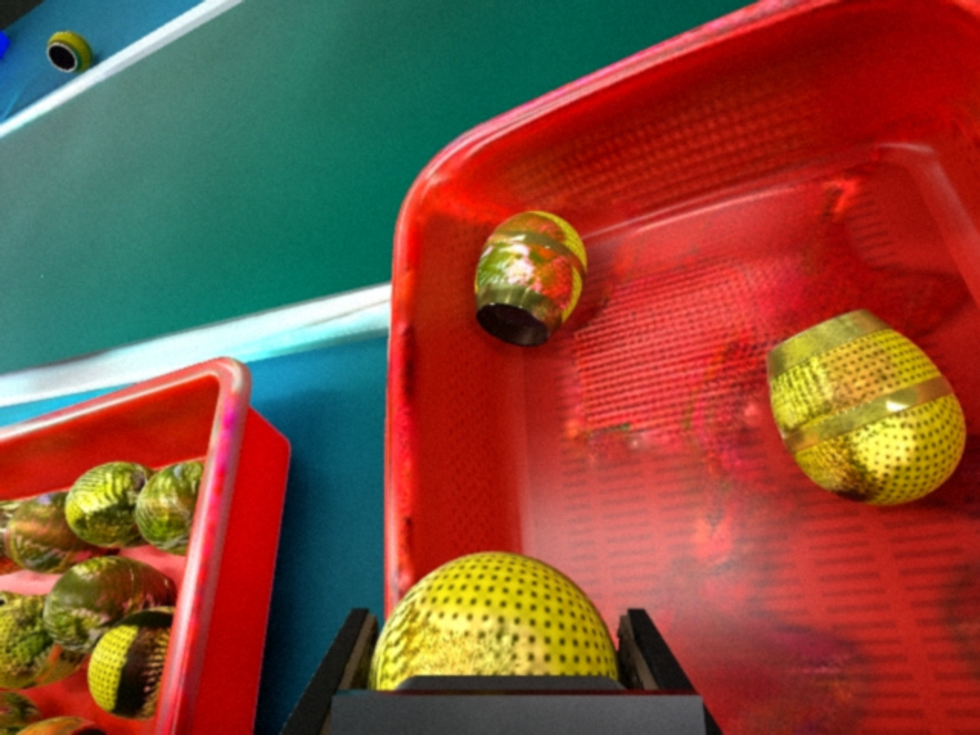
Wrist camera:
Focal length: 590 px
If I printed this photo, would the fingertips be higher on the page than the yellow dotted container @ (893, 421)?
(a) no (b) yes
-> a
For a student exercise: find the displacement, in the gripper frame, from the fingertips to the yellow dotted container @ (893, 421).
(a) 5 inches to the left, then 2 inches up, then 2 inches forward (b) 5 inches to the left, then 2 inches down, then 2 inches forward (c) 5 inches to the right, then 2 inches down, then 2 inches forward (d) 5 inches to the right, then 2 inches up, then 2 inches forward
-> d
